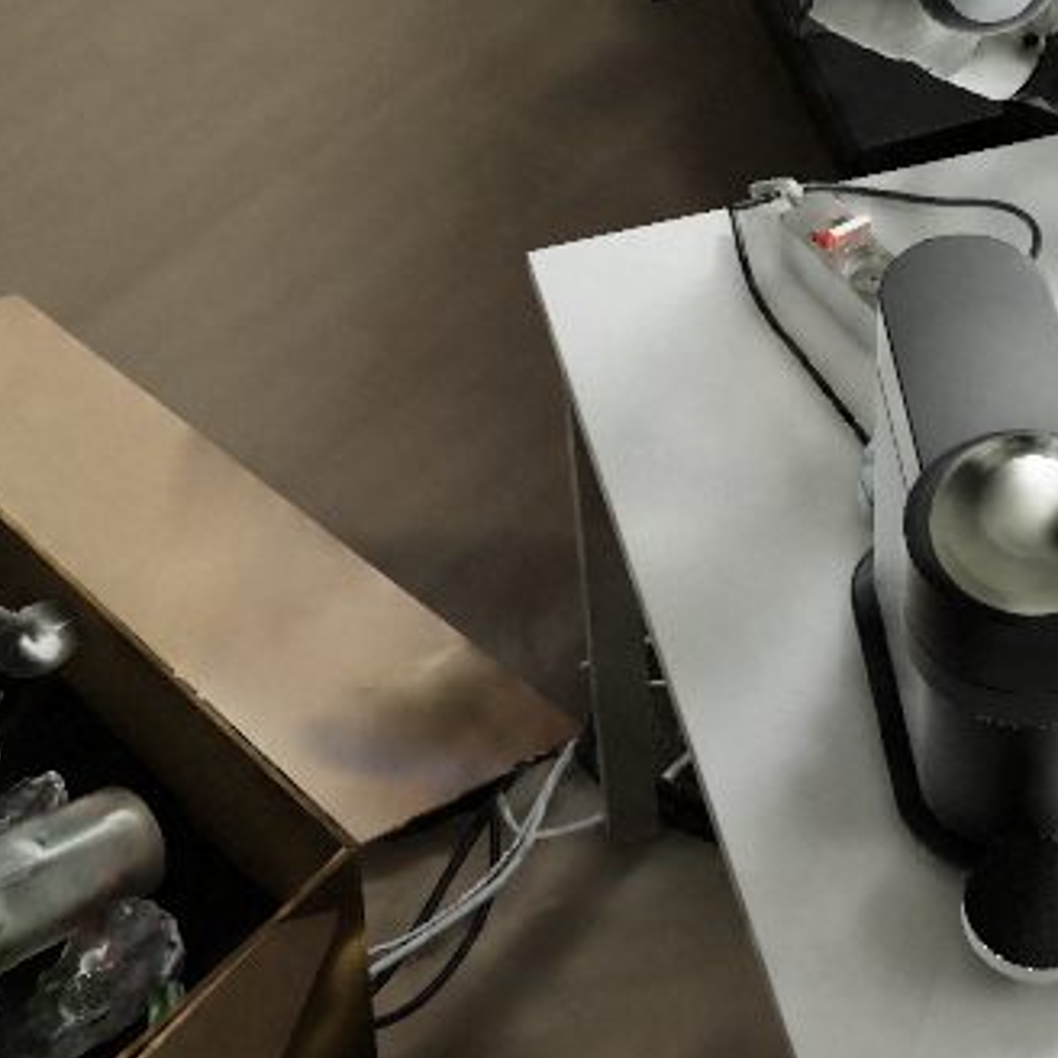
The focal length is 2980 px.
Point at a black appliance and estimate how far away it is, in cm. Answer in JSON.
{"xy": [1037, 608], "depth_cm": 162.0}
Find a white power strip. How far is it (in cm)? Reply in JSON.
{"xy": [833, 256], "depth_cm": 217.0}
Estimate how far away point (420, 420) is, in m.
3.111
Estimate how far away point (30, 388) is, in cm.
255.6
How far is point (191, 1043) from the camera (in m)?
2.073
